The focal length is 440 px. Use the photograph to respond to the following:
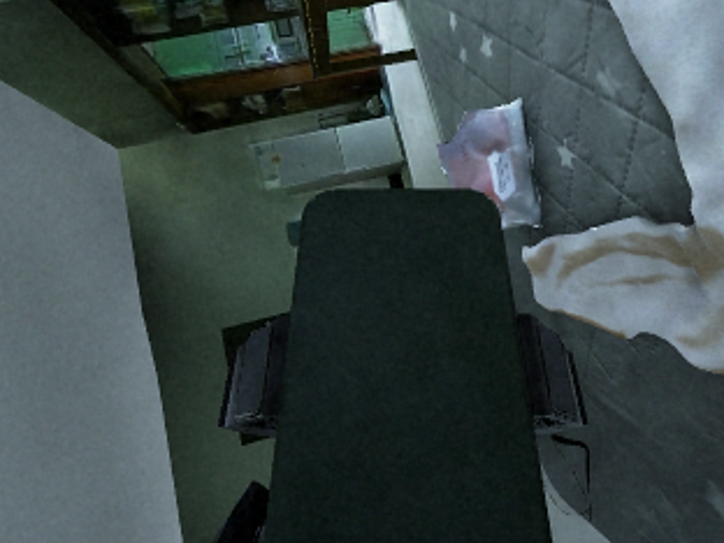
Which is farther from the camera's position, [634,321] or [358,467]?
[634,321]

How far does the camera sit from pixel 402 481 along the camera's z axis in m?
0.117

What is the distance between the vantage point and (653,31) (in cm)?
18.1

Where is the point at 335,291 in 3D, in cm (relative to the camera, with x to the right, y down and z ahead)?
(-0.7, 0.4, 13.7)

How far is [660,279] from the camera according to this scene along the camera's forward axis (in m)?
0.252

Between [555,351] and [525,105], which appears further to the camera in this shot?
[525,105]

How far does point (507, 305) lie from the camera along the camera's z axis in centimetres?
13.1

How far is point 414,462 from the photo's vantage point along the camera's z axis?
0.388ft

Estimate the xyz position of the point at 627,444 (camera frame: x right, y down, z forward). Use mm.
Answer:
(208, 127, 354)

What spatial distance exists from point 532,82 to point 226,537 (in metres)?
0.541

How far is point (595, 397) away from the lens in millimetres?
384

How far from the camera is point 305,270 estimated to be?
0.459 feet

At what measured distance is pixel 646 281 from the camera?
0.263m

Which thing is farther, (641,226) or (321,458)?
(641,226)

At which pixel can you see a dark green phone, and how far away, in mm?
(374,349), 129 mm

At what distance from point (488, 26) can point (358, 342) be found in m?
0.365

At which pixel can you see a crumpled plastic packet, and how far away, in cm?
[479, 151], 36.4 cm

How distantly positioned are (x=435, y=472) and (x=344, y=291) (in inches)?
2.06

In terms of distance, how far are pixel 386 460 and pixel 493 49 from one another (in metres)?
0.380
